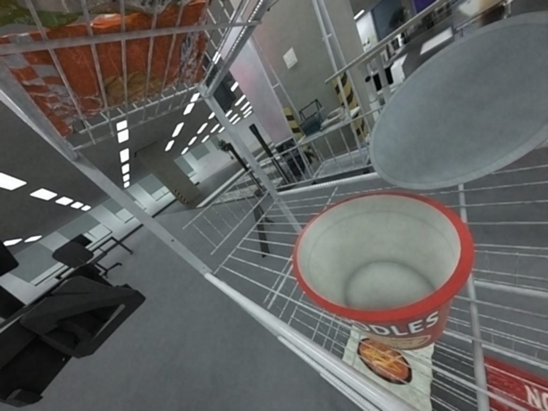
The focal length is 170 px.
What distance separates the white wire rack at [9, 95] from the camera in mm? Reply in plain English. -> 106mm from the camera.
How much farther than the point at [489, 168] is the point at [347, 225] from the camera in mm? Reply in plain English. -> Around 67mm, I think.
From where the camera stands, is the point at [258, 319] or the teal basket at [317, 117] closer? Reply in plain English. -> The point at [258, 319] is nearer.
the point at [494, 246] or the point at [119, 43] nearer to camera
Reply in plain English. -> It looks like the point at [494, 246] is nearer.
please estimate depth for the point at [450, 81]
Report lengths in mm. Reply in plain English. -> Roughly 101mm.
